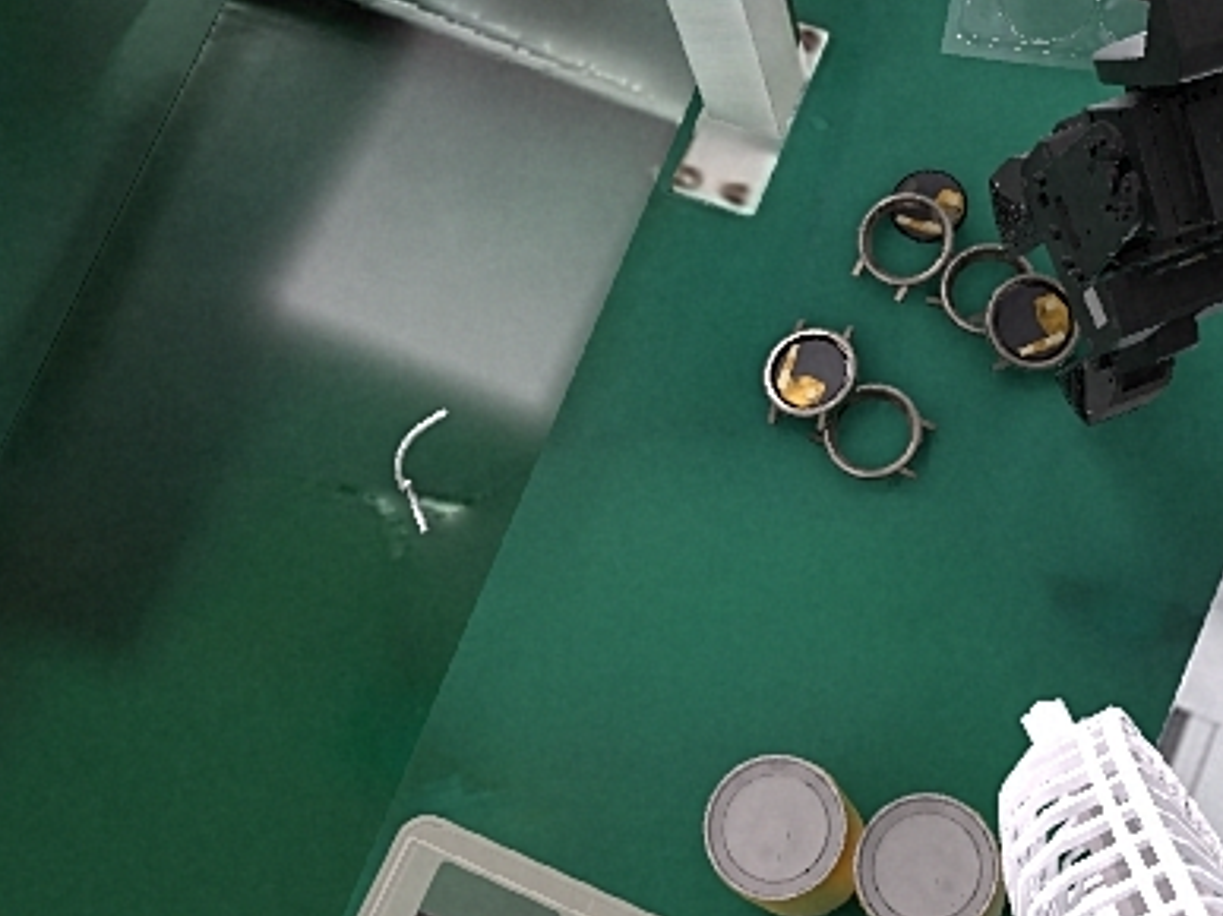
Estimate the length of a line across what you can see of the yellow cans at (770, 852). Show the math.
Real span ≈ 5.5 cm
Opposite edges: (733, 890), (837, 786)
Span in pixels = √((837 − 733)² + (890 − 786)²) = 147 px
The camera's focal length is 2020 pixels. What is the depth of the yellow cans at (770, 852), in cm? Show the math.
Distance = focal length × real span / span in pixels = 2020 × 5.5 / 147 = 75.6 cm
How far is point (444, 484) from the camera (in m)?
0.921
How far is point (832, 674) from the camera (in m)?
0.878
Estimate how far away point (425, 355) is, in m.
0.941
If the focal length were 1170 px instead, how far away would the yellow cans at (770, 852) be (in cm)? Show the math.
Distance = focal length × real span / span in pixels = 1170 × 5.5 / 147 = 43.8 cm
